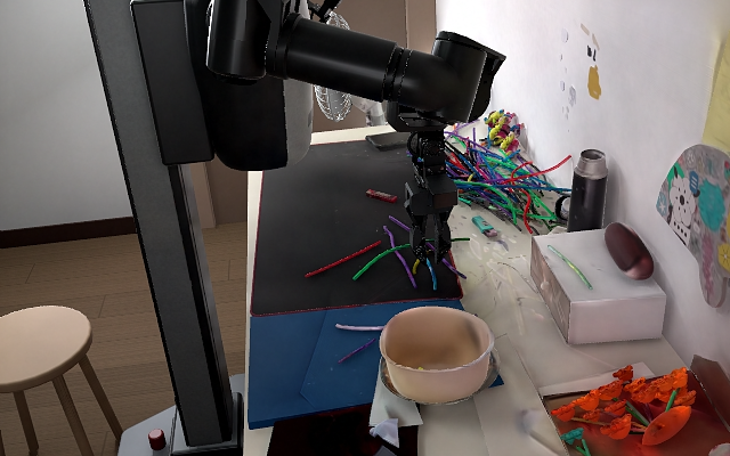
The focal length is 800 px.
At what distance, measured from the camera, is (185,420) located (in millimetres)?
1634

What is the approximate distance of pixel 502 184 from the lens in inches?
70.29

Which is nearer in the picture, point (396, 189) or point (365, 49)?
point (365, 49)

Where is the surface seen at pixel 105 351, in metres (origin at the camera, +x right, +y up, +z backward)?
(-0.863, -0.412, -2.657)

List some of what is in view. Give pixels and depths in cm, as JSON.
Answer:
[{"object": "maroon glasses case", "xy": [627, 254], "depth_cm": 135.3}, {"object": "beige basin", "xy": [453, 358], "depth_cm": 128.9}, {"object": "black thermos flask", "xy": [584, 208], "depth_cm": 150.9}, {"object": "orange pipe cleaner flowers", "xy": [657, 434], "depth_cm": 109.9}, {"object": "blue mat", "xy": [309, 348], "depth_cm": 137.3}, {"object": "white box", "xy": [606, 312], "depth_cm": 131.7}]

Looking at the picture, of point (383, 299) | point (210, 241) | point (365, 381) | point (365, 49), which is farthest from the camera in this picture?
point (210, 241)

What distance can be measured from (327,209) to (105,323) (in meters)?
1.33

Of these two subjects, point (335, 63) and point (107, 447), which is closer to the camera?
point (335, 63)

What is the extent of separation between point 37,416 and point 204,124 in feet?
4.88

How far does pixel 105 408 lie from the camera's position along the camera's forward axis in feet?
7.25

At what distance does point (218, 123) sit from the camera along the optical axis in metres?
1.30

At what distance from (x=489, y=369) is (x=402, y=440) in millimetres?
184

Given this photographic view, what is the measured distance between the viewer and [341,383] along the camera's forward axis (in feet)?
4.18

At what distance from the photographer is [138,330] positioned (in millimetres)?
2753

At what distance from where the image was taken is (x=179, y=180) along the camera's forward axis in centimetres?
138.4

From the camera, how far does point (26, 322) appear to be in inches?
80.12

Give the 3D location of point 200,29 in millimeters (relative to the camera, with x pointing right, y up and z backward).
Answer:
(-249, 300, -1205)

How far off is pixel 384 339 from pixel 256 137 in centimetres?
38.7
